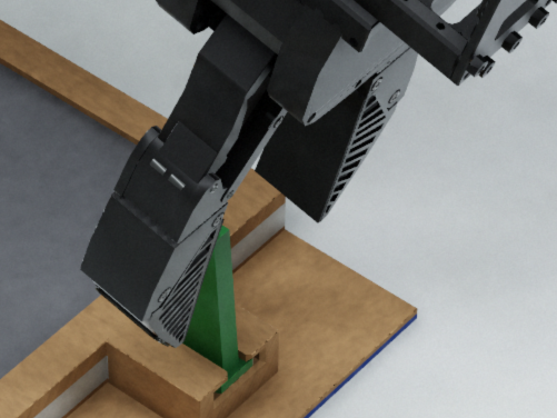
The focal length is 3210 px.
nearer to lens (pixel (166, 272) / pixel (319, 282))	pixel (166, 272)
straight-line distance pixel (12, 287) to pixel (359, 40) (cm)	26.5
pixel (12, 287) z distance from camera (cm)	106.5
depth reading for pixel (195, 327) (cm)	103.4
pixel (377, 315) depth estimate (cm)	108.0
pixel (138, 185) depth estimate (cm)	90.2
